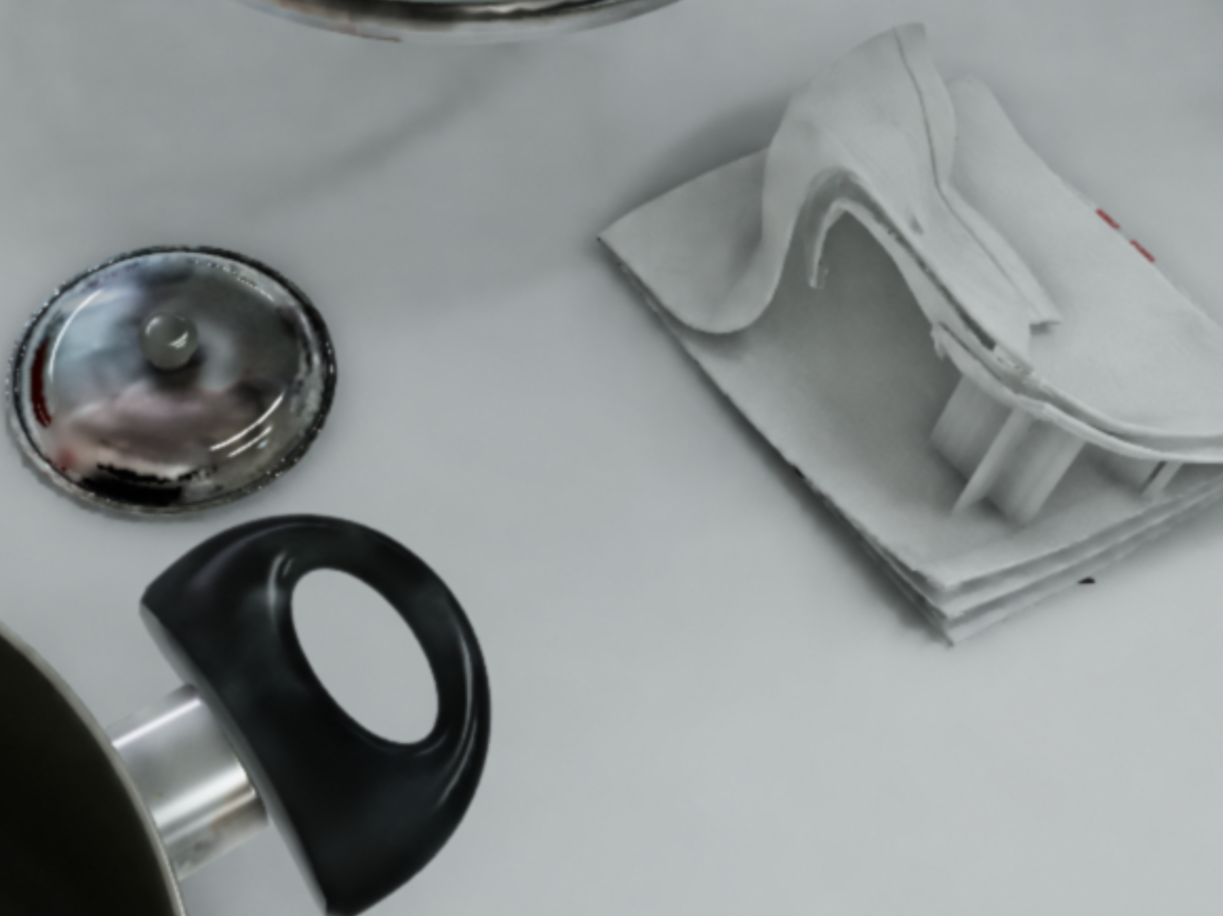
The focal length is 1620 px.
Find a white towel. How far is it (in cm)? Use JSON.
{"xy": [1015, 470], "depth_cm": 44.4}
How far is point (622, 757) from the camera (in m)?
0.42
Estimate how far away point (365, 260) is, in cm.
51.7
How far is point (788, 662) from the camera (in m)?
0.44
